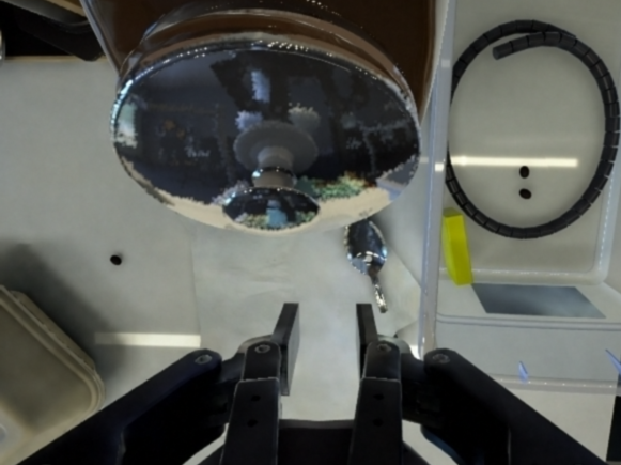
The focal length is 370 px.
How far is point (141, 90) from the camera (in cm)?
11.9
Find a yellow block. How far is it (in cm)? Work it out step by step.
Position in the image: (449, 234)
Edges: (449, 207), (461, 285)
Apparent size = sqrt((461 - 449)^2 + (285 - 207)^2) = 79 px
Physical size: about 6.3 cm
Depth = focal length * physical size / apparent size = 370 * 6.3 / 79 = 29.5 cm
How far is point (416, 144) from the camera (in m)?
0.150
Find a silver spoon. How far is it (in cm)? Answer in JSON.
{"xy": [356, 242], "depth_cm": 31.7}
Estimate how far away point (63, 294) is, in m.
0.341
